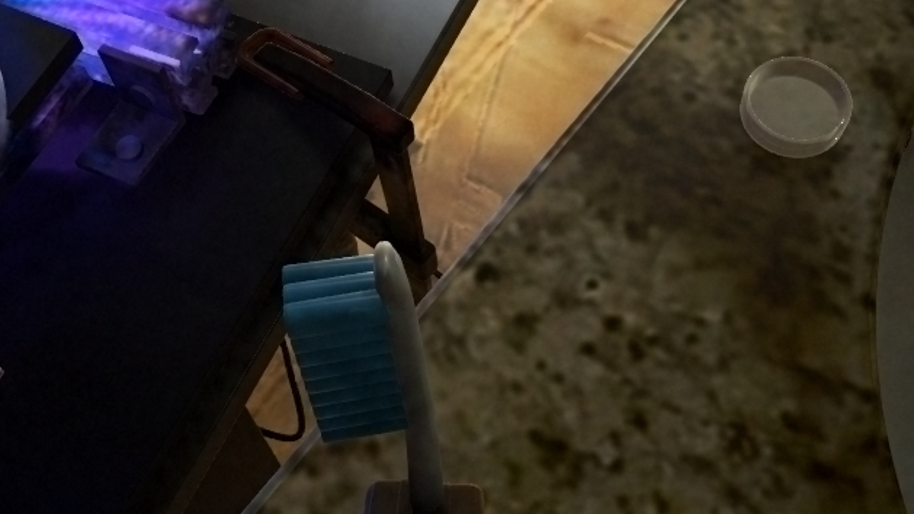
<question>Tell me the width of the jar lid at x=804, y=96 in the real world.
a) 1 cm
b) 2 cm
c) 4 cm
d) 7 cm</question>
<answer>c</answer>
